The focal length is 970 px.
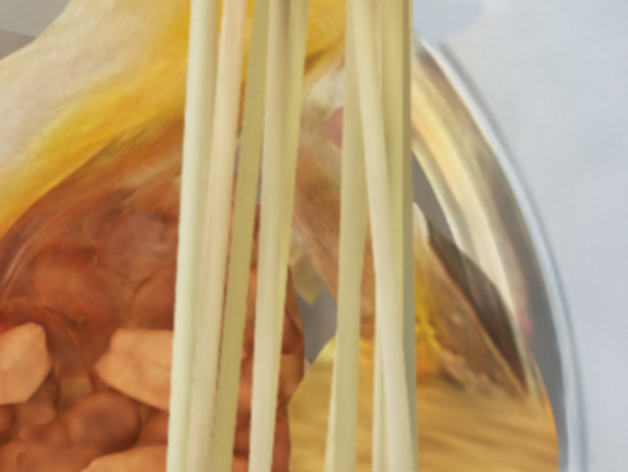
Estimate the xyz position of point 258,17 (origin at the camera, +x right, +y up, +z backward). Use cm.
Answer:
(-0.8, 3.2, -14.2)

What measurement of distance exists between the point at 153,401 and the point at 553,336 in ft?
0.391

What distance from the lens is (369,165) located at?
0.128m

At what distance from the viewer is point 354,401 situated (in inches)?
5.11

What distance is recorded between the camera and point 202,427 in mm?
127

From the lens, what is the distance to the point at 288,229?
0.138 m

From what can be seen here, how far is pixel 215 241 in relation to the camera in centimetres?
13.0

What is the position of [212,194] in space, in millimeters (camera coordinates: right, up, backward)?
(-14, 6, -131)

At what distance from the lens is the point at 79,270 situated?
31.0cm

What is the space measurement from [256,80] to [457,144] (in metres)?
0.159

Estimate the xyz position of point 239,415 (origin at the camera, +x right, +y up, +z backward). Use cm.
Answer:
(-2.3, -5.7, -30.6)

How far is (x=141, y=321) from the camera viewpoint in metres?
0.308

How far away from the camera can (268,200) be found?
0.433ft

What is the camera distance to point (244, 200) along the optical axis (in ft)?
0.451
